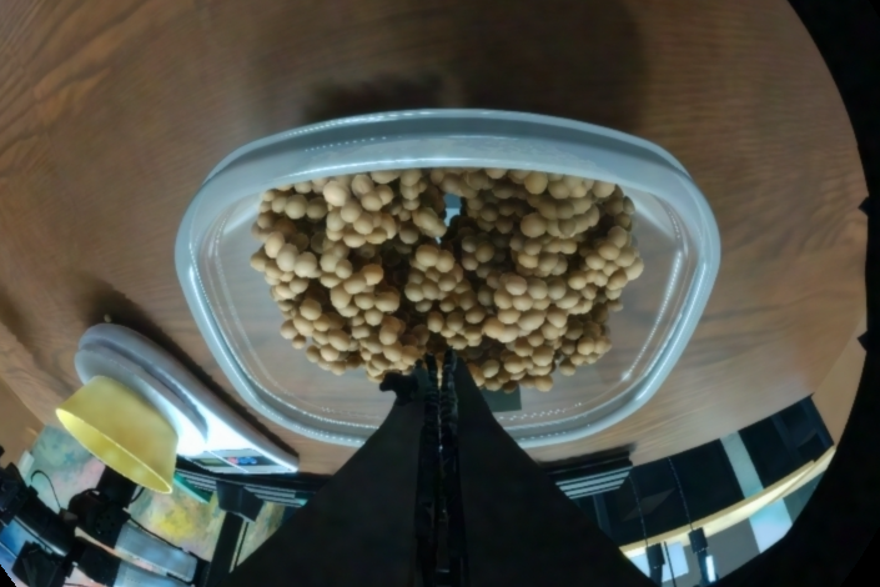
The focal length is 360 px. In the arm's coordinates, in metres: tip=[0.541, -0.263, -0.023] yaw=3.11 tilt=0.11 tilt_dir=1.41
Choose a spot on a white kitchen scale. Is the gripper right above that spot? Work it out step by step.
White kitchen scale: pixel (192, 416)
Spot straight below the gripper: (440, 298)
Error right in the image: about -0.187 m
Error up in the image: about -0.132 m
Image right, in the arm's axes = (cos(yaw), sin(yaw)) = (cos(3.11), sin(3.11)) = (-1.000, 0.032)
Image up, in the arm's axes = (-sin(yaw), cos(yaw)) = (-0.032, -1.000)
Move = error right * image right + error up * image up = -0.187 * (-1.000, 0.032) + (-0.132) * (-0.032, -1.000) = (0.191, 0.126) m
Target = tip + move = (0.541, -0.263) + (0.191, 0.126) = (0.732, -0.137) m
Distance to move = sqrt(0.191^2 + 0.126^2) = 0.229 m
Lined up (within 0.02 m)? 0.229 >= 0.02, so no
